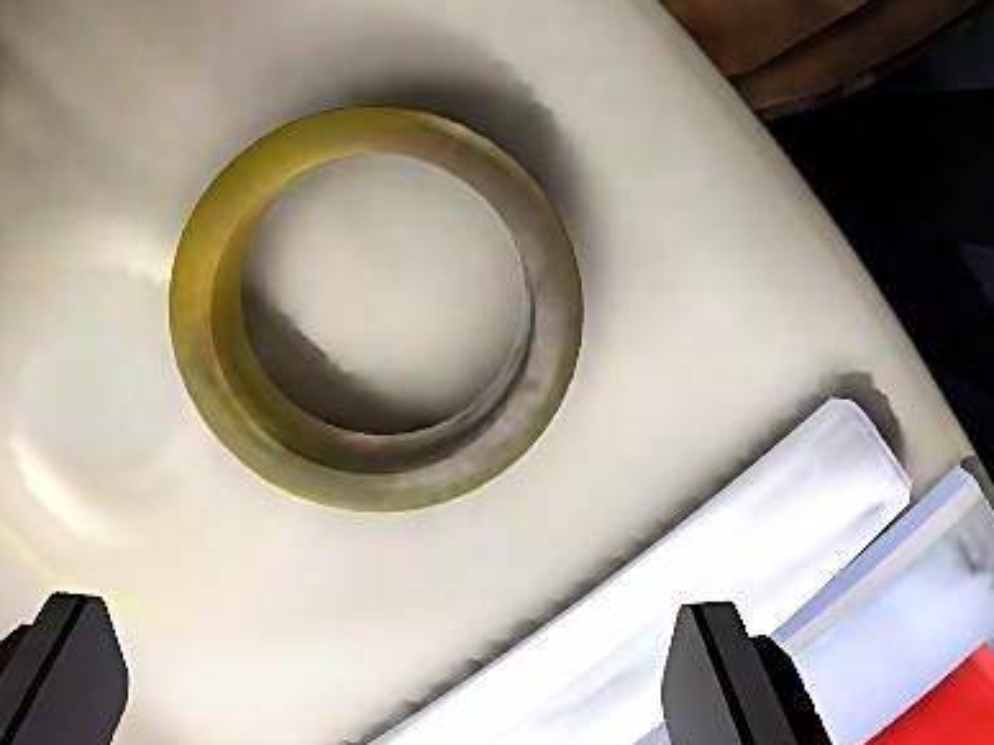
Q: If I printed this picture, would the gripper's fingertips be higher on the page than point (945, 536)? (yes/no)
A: No
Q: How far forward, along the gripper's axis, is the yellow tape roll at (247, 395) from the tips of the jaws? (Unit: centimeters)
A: About 7.2 cm
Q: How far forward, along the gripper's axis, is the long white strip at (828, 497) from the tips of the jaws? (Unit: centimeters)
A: About 6.9 cm
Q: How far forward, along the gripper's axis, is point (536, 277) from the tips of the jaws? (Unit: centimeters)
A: About 6.9 cm
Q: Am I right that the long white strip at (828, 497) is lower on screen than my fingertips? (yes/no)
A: No
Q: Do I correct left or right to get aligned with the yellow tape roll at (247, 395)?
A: Left
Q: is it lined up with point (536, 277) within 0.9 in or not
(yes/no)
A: No
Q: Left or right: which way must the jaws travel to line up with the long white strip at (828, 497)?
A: Right
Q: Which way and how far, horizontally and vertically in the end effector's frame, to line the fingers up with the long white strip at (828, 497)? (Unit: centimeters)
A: 10.8 cm to the right, 2.3 cm down
